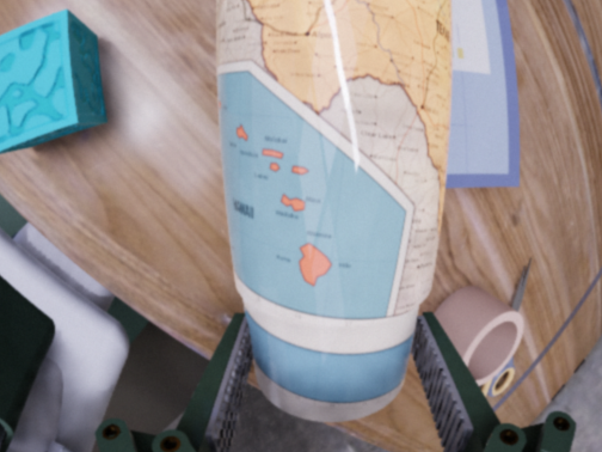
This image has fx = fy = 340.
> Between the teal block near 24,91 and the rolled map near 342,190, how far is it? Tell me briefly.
About 136 mm, straight-line.
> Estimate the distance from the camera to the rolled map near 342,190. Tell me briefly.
Maybe 96 mm.
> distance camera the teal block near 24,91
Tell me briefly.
The depth is 102 mm.
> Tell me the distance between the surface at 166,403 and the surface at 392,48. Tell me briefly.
Roughly 1484 mm in a straight line.
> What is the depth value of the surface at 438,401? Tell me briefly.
Maybe 106 mm.
